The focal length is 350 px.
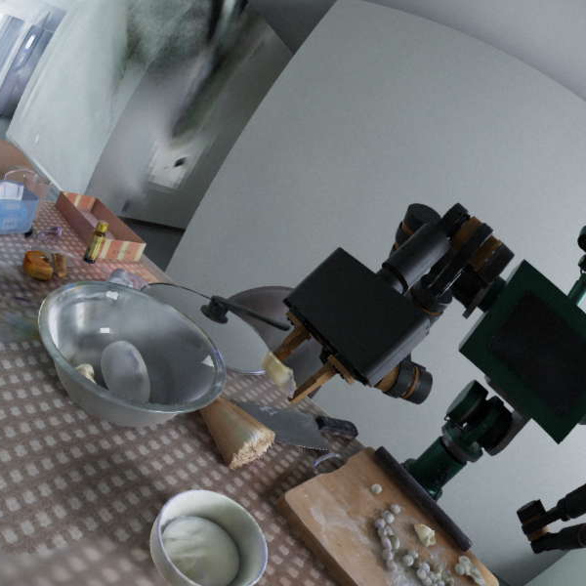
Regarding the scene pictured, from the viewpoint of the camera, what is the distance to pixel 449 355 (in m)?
1.74

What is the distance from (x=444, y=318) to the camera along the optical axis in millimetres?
1755

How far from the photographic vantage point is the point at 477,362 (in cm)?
63.6

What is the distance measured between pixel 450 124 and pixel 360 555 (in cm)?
208.7

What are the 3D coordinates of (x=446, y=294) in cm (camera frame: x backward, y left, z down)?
(-44.8, -21.3, -0.2)

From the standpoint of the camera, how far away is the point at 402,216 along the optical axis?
185.3 cm

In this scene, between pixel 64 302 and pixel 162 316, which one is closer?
pixel 64 302

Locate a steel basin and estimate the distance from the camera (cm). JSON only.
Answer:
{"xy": [191, 367], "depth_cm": 47.6}

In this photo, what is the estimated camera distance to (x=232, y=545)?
272 millimetres

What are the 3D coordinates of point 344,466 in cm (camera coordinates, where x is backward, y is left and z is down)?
(-50.5, -8.6, 27.7)

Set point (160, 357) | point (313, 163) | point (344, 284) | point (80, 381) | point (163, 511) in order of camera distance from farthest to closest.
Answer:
1. point (313, 163)
2. point (160, 357)
3. point (344, 284)
4. point (80, 381)
5. point (163, 511)

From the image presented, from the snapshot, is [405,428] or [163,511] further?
[405,428]

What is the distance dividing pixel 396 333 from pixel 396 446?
1810 mm

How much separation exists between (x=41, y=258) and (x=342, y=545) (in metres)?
0.66

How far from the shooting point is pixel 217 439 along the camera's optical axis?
412 millimetres

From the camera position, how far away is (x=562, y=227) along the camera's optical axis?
147.9 centimetres

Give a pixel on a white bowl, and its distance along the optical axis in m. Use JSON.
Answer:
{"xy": [192, 523], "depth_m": 0.273}

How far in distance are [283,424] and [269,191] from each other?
73.72 inches

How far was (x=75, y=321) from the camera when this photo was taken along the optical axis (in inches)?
16.21
